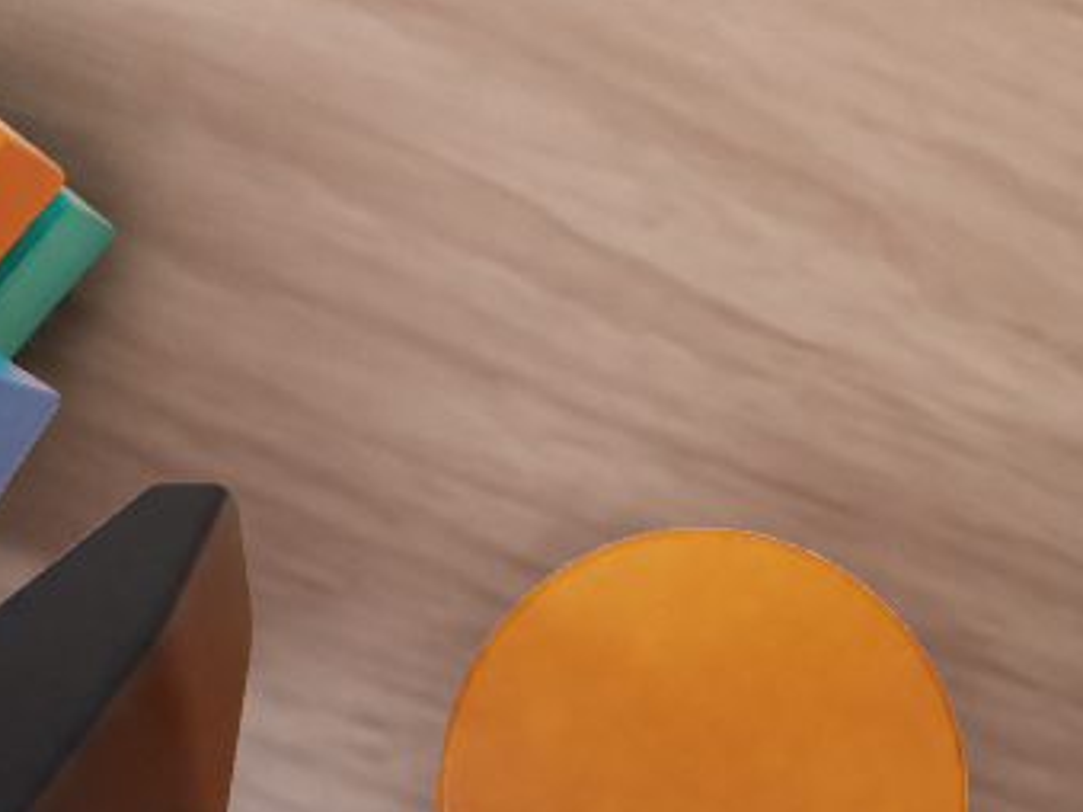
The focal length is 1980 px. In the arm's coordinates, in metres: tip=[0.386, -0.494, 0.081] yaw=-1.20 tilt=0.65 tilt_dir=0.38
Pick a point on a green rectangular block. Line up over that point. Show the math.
Green rectangular block: at (65, 238)
Where the gripper would land: (693, 565)
Offset right in the picture ≈ -0.051 m
Offset up in the picture ≈ 0.026 m
Picture right, in the arm's axes = (cos(yaw), sin(yaw)) = (cos(-1.20), sin(-1.20)) = (0.362, -0.932)
Picture up, in the arm's axes = (-sin(yaw), cos(yaw)) = (0.932, 0.362)
Move = offset right * picture right + offset up * picture up = -0.051 * (0.362, -0.932) + 0.026 * (0.932, 0.362) = (0.006, 0.057) m
Target = tip + move = (0.386, -0.494) + (0.006, 0.057) = (0.392, -0.437) m
Length of the move = sqrt(0.006^2 + 0.057^2) = 0.057 m
Lined up to begin with (within 0.02 m)? 0.057 >= 0.02, so no
